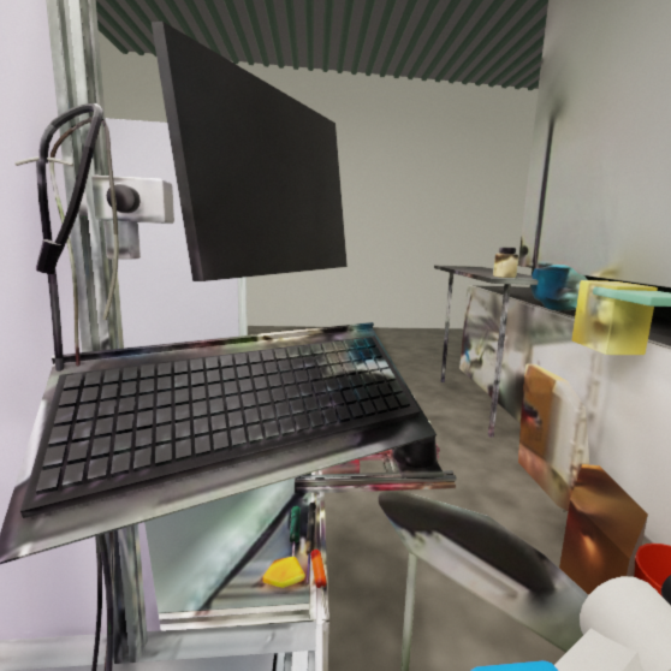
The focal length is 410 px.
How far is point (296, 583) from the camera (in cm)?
67.5
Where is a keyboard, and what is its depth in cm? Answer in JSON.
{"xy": [172, 408], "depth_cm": 38.6}
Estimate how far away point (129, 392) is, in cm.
38.3
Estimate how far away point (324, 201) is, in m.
0.65
